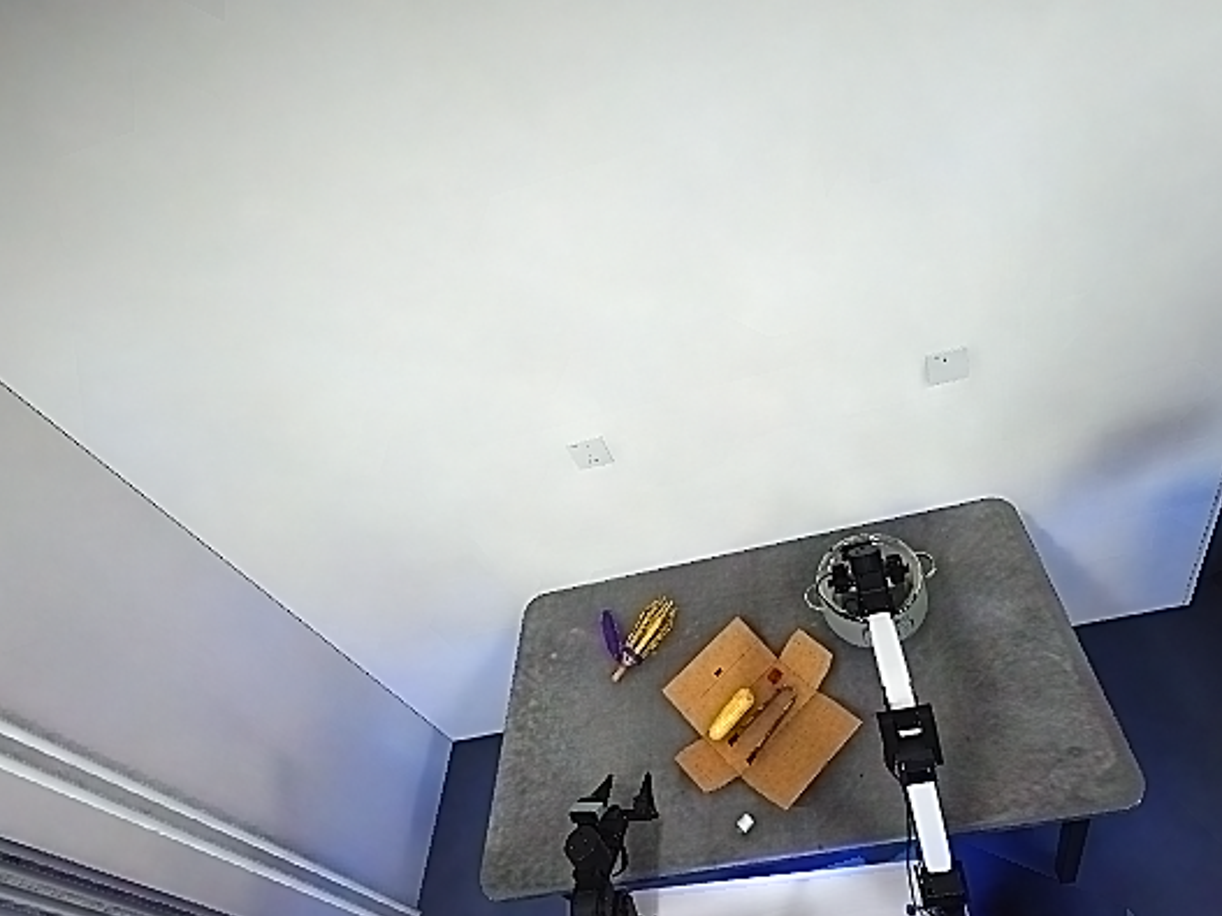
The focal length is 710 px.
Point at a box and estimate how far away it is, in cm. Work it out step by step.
Location: (708, 696)
Opposite edges: (693, 781), (825, 649)
Apparent size = sqrt((825 - 693)**2 + (781 - 649)**2) = 187 px
Real size ~ 40.8 cm
Distance = focal length * real size / apparent size = 710 * 40.8 / 187 = 154.9 cm
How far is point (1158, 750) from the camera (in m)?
2.02
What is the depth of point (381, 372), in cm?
150.0
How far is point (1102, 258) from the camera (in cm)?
140.0
